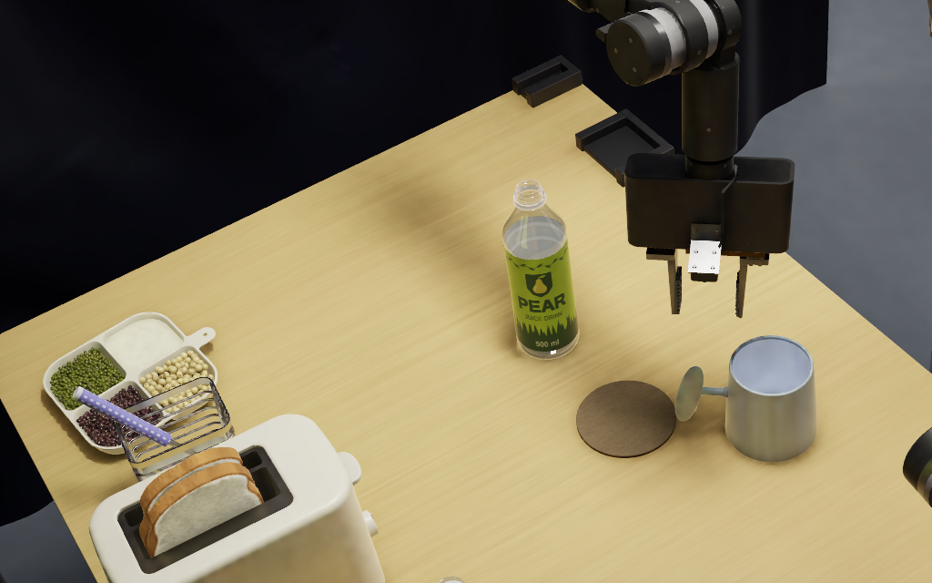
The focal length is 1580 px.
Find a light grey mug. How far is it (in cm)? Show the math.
Pixel: (767, 373)
Opposite edges: (676, 398), (816, 398)
Apparent span = 816 − 676 = 140 px
True span ≈ 13.4 cm
Distance from the camera = focal length × true span / apparent span = 1580 × 13.4 / 140 = 151.2 cm
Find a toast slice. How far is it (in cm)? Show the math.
Pixel: (200, 492)
Opposite edges: (150, 527), (249, 477)
Apparent span = √((249 − 150)² + (527 − 477)²) = 111 px
True span ≈ 9.2 cm
Distance from the camera = focal length × true span / apparent span = 1580 × 9.2 / 111 = 131.0 cm
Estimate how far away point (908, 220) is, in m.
2.85
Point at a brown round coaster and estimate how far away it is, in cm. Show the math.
Pixel: (632, 415)
Opposite edges: (576, 419), (676, 419)
Apparent span = 676 − 576 = 100 px
True span ≈ 10.1 cm
Distance from the camera = focal length × true span / apparent span = 1580 × 10.1 / 100 = 159.6 cm
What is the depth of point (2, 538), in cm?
259.2
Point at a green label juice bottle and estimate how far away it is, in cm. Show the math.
Pixel: (551, 294)
Opposite edges: (508, 272), (570, 265)
Apparent span = √((570 − 508)² + (272 − 265)²) = 62 px
True span ≈ 6.4 cm
Distance from the camera = focal length × true span / apparent span = 1580 × 6.4 / 62 = 163.1 cm
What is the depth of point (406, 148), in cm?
197.3
